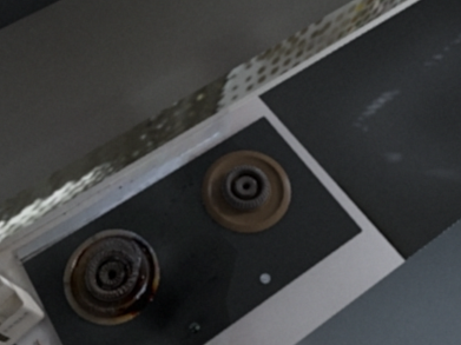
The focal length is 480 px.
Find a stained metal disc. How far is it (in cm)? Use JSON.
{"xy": [144, 261], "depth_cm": 115.8}
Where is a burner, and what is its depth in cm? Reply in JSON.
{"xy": [132, 273], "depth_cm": 112.1}
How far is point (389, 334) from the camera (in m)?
1.879
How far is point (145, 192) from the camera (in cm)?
123.9
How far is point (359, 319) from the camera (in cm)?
191.0
